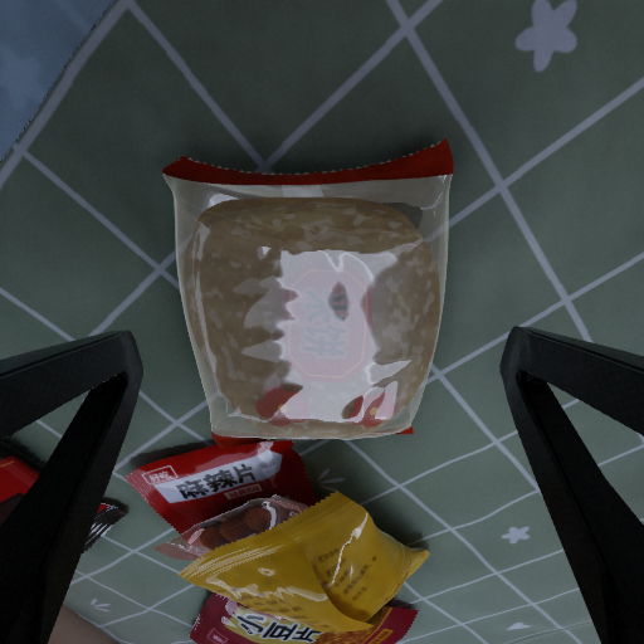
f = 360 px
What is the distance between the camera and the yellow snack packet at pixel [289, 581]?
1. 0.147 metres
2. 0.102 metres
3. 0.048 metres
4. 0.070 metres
1
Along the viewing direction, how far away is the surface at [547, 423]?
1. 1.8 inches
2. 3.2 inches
2
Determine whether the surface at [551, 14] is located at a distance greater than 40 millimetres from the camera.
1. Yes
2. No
1
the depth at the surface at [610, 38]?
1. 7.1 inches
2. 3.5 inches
2
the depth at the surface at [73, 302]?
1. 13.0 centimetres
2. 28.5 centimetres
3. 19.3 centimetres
1
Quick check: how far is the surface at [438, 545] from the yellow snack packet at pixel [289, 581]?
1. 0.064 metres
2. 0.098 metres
2
